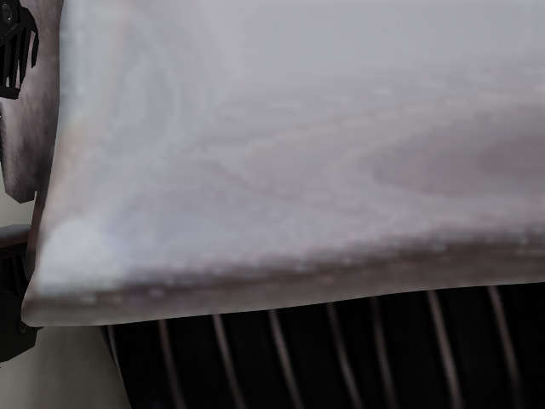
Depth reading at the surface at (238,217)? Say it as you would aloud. eleven centimetres
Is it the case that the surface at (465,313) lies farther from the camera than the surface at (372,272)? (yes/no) yes
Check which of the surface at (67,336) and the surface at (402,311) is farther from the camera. the surface at (67,336)
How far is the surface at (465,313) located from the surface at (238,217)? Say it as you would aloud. seven centimetres
